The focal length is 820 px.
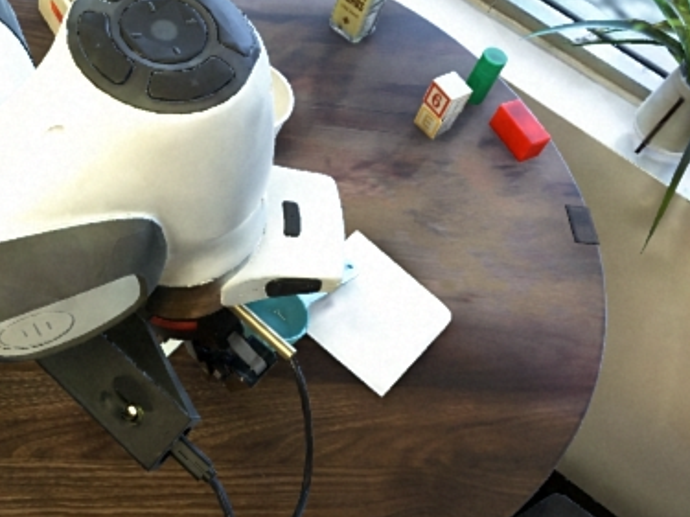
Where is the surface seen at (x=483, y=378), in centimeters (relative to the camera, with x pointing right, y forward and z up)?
(12.4, 76.5, -11.0)

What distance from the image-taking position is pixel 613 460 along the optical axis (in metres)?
1.734

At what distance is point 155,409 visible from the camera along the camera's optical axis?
0.406m

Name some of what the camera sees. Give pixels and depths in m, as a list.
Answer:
- green cylinder (486, 65): 0.926 m
- red block (521, 131): 0.921 m
- white paper towel (403, 315): 0.772 m

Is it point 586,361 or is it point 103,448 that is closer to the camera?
point 103,448

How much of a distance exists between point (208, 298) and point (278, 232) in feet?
0.164

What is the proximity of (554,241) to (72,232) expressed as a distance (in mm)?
667

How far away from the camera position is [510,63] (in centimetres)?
136.4

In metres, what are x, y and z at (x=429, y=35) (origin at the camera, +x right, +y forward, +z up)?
(0.096, 1.018, 0.262)

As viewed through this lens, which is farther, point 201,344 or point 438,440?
point 438,440

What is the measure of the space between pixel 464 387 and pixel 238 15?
0.508 meters

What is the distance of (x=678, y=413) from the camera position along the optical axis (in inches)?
61.32

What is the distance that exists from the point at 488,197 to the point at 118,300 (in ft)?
2.026

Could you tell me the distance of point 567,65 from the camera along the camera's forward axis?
1399 millimetres

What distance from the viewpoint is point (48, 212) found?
0.960 feet

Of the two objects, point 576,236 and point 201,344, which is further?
point 576,236

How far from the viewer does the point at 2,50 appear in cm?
33.7

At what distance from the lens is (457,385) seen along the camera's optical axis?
2.467 feet
